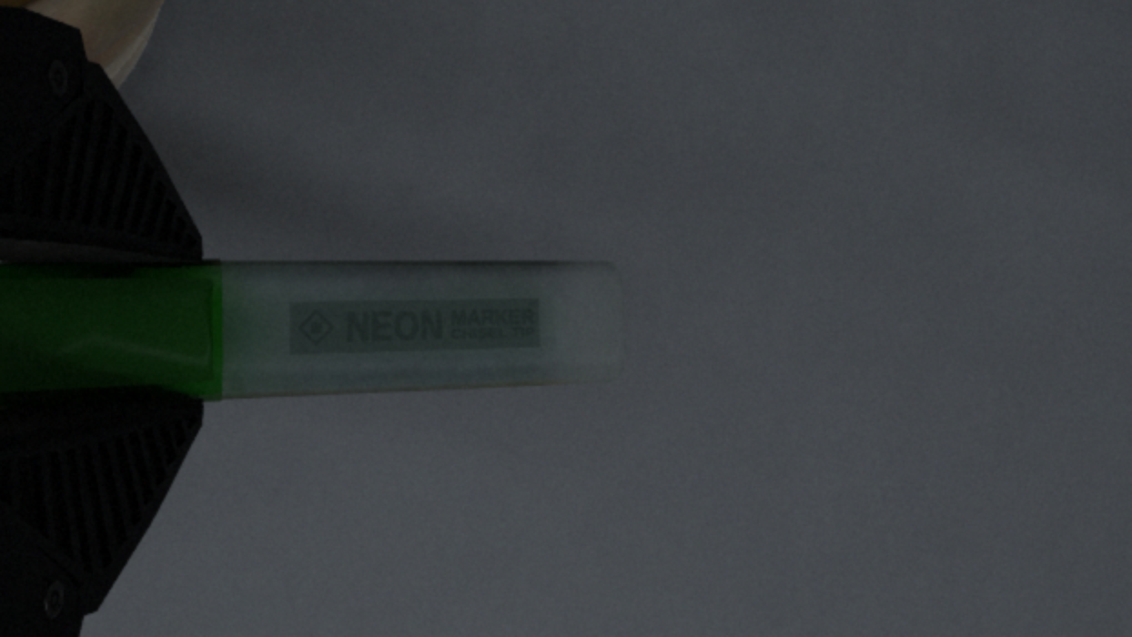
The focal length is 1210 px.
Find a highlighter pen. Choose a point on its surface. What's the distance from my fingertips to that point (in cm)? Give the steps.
Where the fingertips would meet: pixel (122, 331), depth ≈ 20.1 cm
Highlighter pen: pixel (423, 303), depth ≈ 21.4 cm
Ahead = object depth − fingertip depth = 21.4 − 20.1 = 1.3 cm
Right of the fingertips ≈ 4.9 cm
Down from the fingertips ≈ -0.4 cm
Straight-line distance = √(ahead² + right² + down²) = √(1.3² + 4.9² + (-0.4)²) = 5.1 cm
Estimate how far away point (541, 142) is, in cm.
37.4
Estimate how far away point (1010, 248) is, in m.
0.450
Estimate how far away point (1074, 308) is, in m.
0.461
